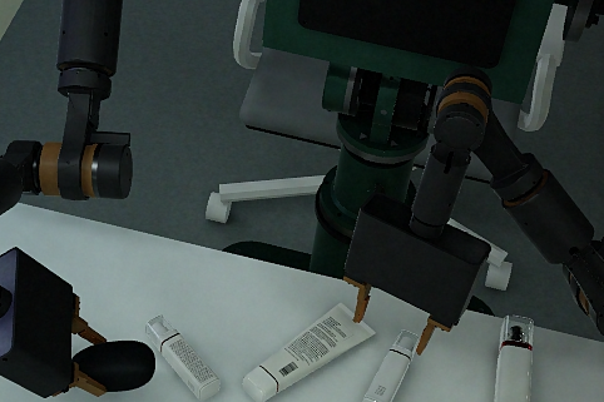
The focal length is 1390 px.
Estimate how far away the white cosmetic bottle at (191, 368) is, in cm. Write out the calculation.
Physical size ~ 9.5 cm
Edge pixels: (163, 334), (213, 394)
Size in the image = sqrt((213 - 163)**2 + (394 - 334)**2) = 78 px
Depth = focal length * physical size / size in the image = 1390 * 9.5 / 78 = 169.3 cm
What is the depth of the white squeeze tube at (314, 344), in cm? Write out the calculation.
Physical size ~ 5.1 cm
Edge pixels: (305, 329), (325, 363)
Size in the image = sqrt((325 - 305)**2 + (363 - 329)**2) = 39 px
Depth = focal length * physical size / size in the image = 1390 * 5.1 / 39 = 181.8 cm
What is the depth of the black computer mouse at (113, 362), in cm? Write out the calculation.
Physical size ~ 5.9 cm
Edge pixels: (113, 340), (113, 391)
Size in the image = 391 - 340 = 51 px
Depth = focal length * physical size / size in the image = 1390 * 5.9 / 51 = 160.8 cm
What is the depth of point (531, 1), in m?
1.527
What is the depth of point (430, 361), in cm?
170.6
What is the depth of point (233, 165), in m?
2.933
